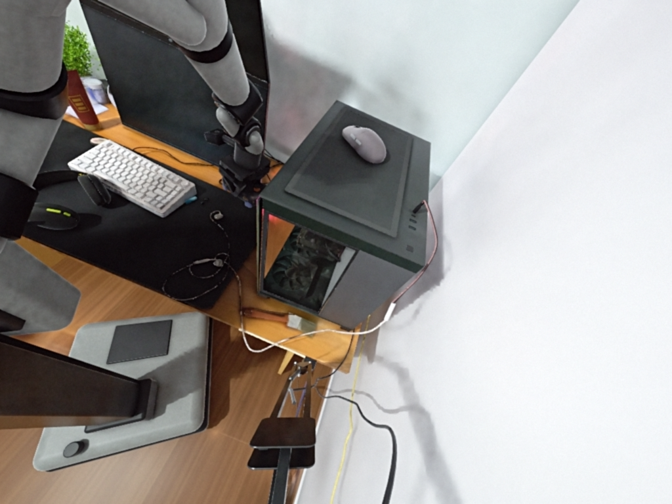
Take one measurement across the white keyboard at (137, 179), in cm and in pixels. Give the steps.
True span ≈ 32.3 cm
Edges: (85, 152), (183, 203)
Apparent span = sqrt((183 - 85)^2 + (203 - 152)^2) = 110 px
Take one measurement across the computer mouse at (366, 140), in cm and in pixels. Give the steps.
True span ≈ 5.5 cm
Edges: (356, 151), (375, 132)
Apparent span = sqrt((375 - 356)^2 + (151 - 132)^2) = 27 px
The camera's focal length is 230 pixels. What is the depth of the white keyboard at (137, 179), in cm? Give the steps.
Distance = focal length * true span / apparent span = 230 * 32.3 / 110 = 67.5 cm
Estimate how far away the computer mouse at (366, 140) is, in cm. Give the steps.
Distance = focal length * true span / apparent span = 230 * 5.5 / 27 = 46.9 cm
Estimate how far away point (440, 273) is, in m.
0.611
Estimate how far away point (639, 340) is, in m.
0.214
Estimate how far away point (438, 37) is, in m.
0.636
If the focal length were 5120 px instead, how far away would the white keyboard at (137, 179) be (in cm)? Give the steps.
Distance = focal length * true span / apparent span = 5120 * 32.3 / 110 = 1503.4 cm
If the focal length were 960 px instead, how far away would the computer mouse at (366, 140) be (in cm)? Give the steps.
Distance = focal length * true span / apparent span = 960 * 5.5 / 27 = 195.6 cm
